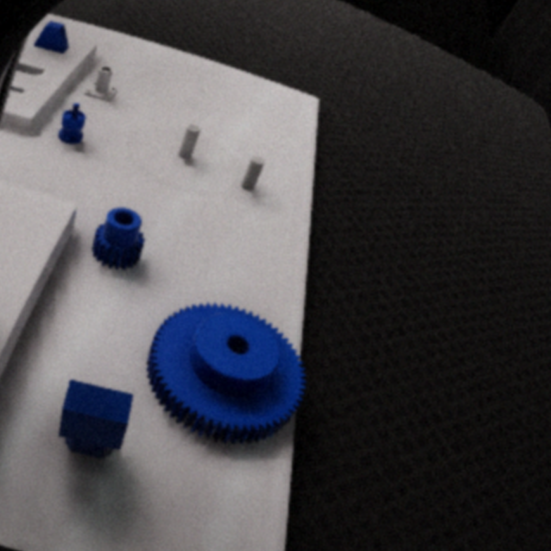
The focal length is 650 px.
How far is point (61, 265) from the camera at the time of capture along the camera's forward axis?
267 mm

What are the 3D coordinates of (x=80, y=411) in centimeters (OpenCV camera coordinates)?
(-6.0, 4.1, 18.8)

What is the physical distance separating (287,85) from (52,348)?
330 mm

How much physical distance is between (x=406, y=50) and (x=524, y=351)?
44.8 cm

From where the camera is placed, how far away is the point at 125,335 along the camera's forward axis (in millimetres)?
251

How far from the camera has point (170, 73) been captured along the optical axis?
1.411 ft

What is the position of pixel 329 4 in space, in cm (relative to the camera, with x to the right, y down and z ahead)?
(6.2, -32.3, 72.0)

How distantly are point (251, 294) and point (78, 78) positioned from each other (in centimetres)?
19.9

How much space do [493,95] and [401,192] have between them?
0.34 m

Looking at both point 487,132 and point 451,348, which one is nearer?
point 451,348

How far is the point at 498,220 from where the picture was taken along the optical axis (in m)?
0.46

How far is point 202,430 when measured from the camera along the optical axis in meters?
0.23

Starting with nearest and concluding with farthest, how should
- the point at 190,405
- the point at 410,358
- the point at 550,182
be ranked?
the point at 190,405, the point at 410,358, the point at 550,182

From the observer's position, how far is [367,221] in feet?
1.27

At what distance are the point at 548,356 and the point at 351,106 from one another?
0.26 m

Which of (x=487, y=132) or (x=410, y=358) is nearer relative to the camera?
(x=410, y=358)

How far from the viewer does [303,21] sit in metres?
0.64

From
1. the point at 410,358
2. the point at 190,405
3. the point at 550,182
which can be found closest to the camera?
the point at 190,405

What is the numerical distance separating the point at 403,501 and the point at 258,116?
27.3 centimetres

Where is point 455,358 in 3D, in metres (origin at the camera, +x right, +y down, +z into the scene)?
(0.094, 0.042, 0.325)

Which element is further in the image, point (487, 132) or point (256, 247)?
point (487, 132)

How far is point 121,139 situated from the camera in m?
0.35

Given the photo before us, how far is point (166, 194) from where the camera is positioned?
32.7 centimetres
